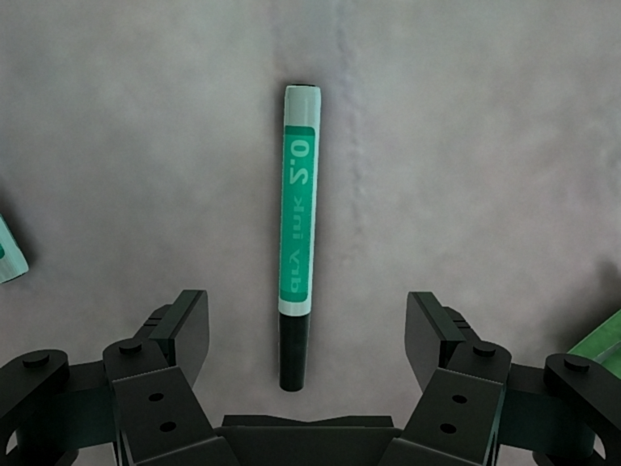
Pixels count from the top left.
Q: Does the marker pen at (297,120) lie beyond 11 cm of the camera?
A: yes
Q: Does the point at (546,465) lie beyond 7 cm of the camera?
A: yes
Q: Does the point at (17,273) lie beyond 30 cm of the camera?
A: no
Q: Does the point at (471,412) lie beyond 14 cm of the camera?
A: no
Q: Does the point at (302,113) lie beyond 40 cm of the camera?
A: no
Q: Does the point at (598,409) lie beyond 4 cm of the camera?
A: yes
